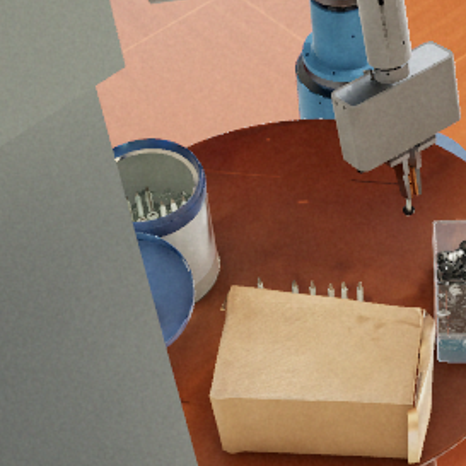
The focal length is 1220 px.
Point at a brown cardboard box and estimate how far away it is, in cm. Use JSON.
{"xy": [335, 361], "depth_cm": 123.3}
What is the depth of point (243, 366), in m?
1.242
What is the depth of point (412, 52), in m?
1.323
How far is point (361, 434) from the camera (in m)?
1.246
